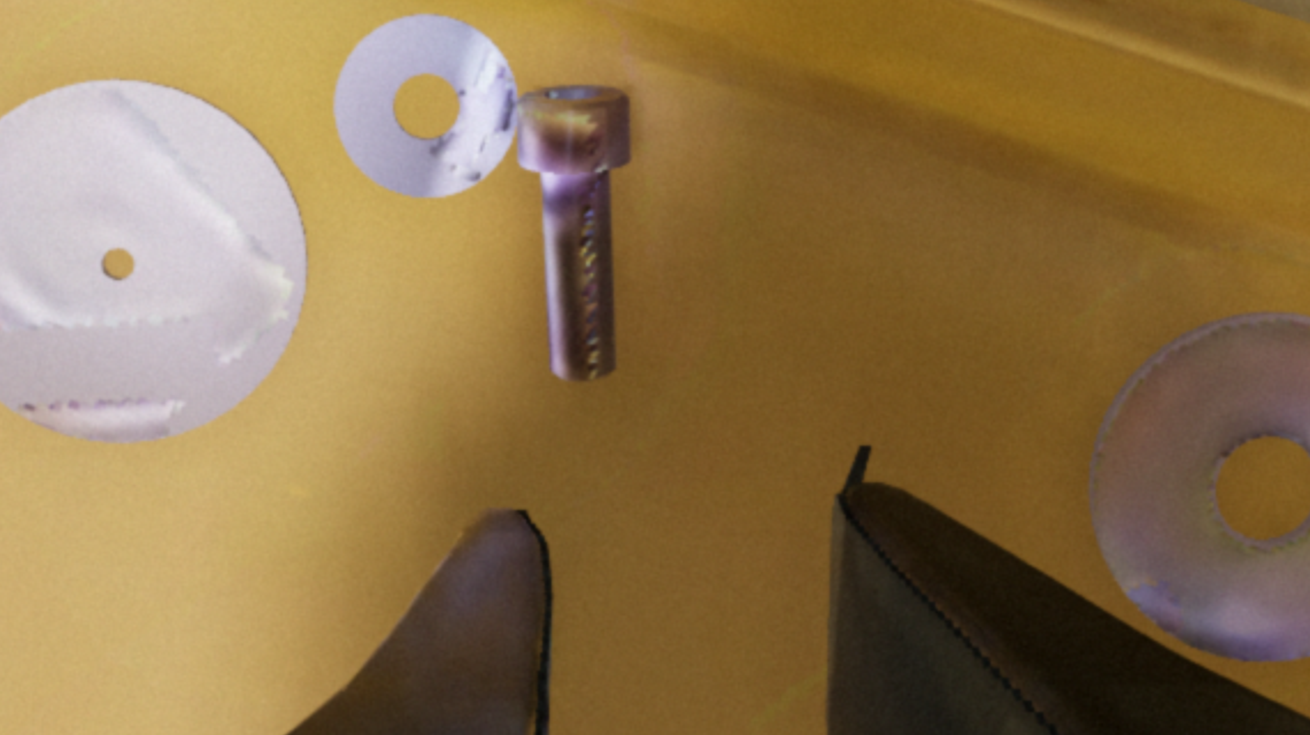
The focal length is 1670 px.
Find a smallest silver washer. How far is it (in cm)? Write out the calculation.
Location: (380, 148)
Edge pixels: (425, 13), (425, 196)
Size in pixels = 196 - 13 = 183 px
Actual size: about 1.7 cm
Depth = focal length * actual size / size in pixels = 1670 * 1.7 / 183 = 15.5 cm
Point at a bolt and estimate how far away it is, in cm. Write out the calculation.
Location: (578, 260)
Edge pixels: (571, 85), (585, 380)
Size in pixels = sqrt((585 - 571)^2 + (380 - 85)^2) = 295 px
Actual size: about 2.6 cm
Depth = focal length * actual size / size in pixels = 1670 * 2.6 / 295 = 14.7 cm
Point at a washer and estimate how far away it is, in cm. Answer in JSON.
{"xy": [83, 155], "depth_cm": 15.1}
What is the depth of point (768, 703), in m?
0.159
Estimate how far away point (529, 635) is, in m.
0.078
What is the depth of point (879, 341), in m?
0.155
